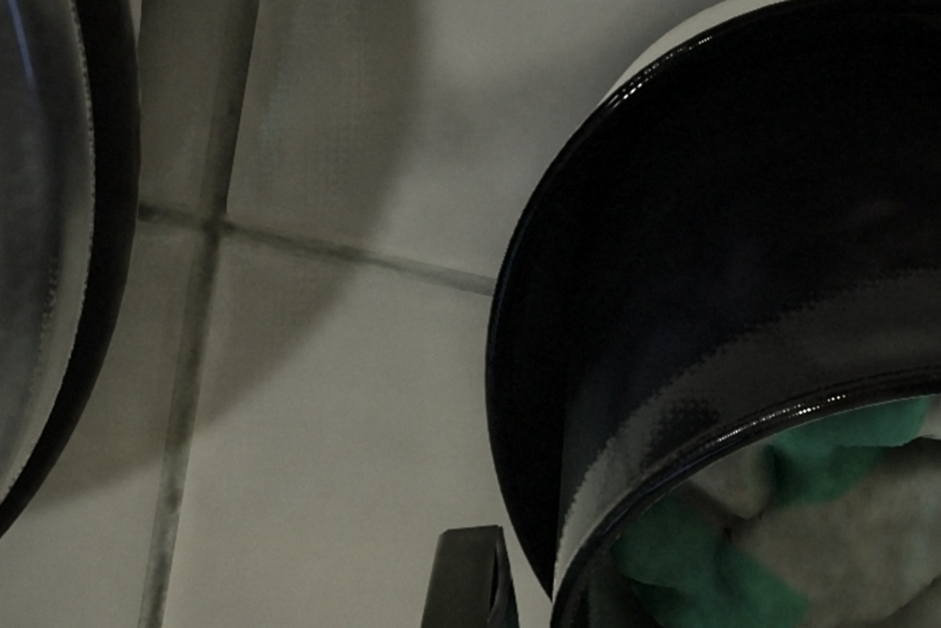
Which direction and how far sideways to align the fingertips with pixel (276, 98) (meters)? 0.074 to the left
Up or down in the image to point at pixel (276, 98)? up
